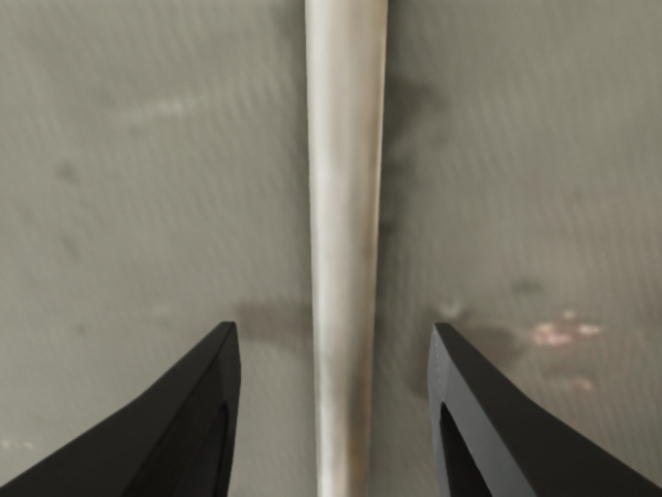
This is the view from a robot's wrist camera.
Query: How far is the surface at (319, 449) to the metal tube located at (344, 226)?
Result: About 66mm
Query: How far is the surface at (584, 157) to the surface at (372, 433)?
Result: About 92mm
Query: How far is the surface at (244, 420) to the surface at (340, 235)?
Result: About 79mm
